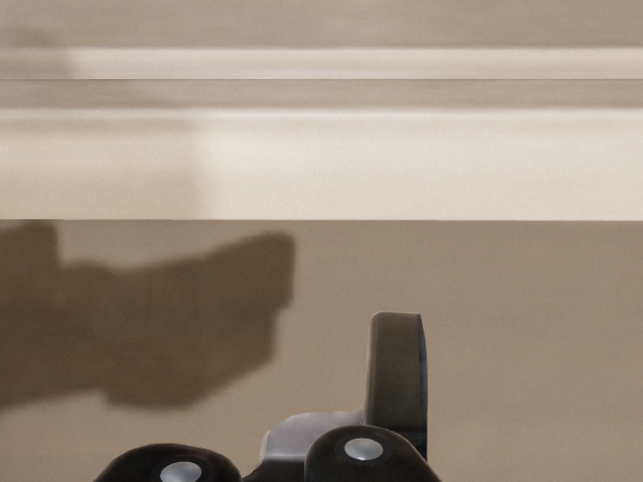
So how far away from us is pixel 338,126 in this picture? Depth: 189 millimeters.
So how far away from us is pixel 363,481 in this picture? Depth: 116 millimeters.
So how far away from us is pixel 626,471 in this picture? Depth: 342 millimeters.
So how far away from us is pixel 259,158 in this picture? Depth: 192 millimeters.
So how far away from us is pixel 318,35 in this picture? Depth: 241 millimeters.
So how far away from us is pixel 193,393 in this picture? Depth: 343 millimeters.
